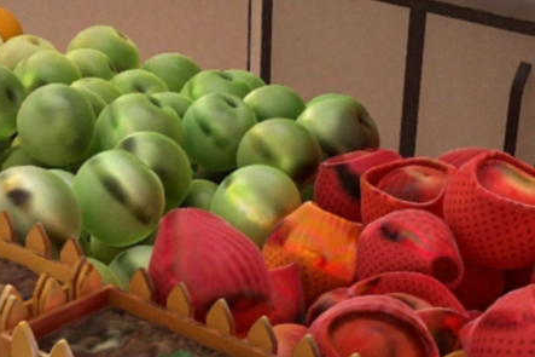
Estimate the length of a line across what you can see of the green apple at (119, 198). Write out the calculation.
Actual span ≈ 7.7 cm
Edge pixels: (107, 151), (132, 243)
Span in pixels = √((132 − 107)² + (243 − 151)²) = 95 px
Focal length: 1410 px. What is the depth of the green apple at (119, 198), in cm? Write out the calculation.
Distance = focal length × actual span ÷ span in pixels = 1410 × 7.7 ÷ 95 = 114.3 cm
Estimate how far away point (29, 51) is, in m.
1.576
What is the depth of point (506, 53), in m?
2.943
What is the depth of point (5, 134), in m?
1.352
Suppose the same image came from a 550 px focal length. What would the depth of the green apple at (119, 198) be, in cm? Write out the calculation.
Distance = focal length × actual span ÷ span in pixels = 550 × 7.7 ÷ 95 = 44.6 cm
